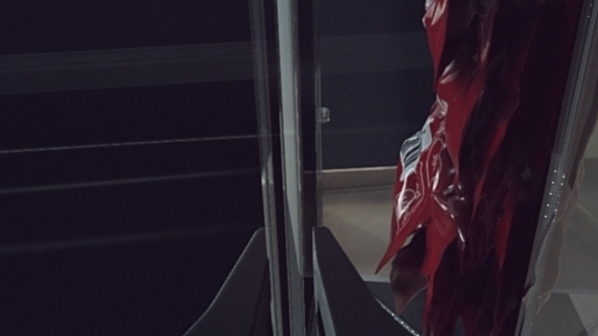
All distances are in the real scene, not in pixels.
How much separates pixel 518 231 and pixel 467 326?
0.041 meters

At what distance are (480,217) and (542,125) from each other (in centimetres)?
3.6

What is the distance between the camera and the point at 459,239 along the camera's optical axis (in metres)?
0.132

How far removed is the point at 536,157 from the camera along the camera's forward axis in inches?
4.57

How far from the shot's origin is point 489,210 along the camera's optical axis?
0.155 m

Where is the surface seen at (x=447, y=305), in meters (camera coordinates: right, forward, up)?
(0.039, 0.136, -0.037)

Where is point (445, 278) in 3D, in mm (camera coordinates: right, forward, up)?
(37, 130, -28)

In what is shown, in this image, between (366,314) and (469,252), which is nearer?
(366,314)

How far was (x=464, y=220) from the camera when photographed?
136 mm

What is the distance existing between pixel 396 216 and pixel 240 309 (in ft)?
0.341

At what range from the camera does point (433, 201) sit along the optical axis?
0.482ft

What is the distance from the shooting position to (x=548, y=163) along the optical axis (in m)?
0.142

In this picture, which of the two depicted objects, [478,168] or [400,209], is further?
[400,209]

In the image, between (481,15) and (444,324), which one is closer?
(481,15)

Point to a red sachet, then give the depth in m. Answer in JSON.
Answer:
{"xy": [502, 24], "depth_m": 0.111}

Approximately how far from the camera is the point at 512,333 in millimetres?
147

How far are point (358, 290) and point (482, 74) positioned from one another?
5.4 cm

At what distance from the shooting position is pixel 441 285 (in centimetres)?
13.2
